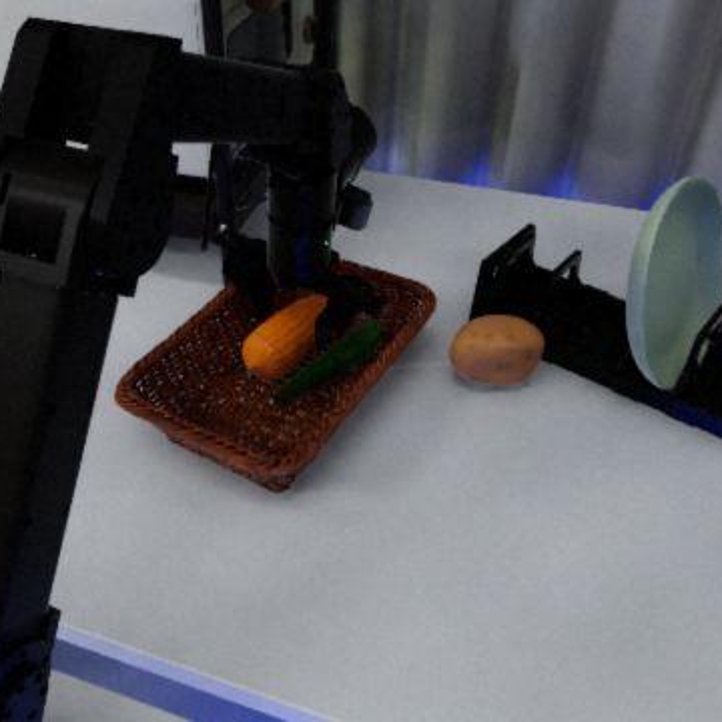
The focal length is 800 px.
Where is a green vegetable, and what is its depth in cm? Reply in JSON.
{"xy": [323, 368], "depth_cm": 74.0}
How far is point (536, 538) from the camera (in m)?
0.628
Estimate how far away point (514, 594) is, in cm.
58.9
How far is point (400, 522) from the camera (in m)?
0.644
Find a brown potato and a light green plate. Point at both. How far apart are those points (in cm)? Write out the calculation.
Brown potato: pixel (508, 355), depth ≈ 72.9 cm
Light green plate: pixel (666, 315), depth ≈ 74.7 cm
Difference in the image plane ≈ 15.9 cm
Depth difference = 74.7 - 72.9 = 1.8 cm
Distance = sqrt(difference in the image plane^2 + depth difference^2) = sqrt(15.9^2 + 1.8^2) = 16.0 cm
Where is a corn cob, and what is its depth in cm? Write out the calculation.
Pixel: (271, 349)
Edge pixels: (270, 316), (306, 352)
Size in pixels = sqrt((306 - 270)^2 + (352 - 316)^2) = 51 px
Real size ≈ 4.9 cm
Distance from the camera = focal length * real size / size in pixels = 800 * 4.9 / 51 = 76.9 cm
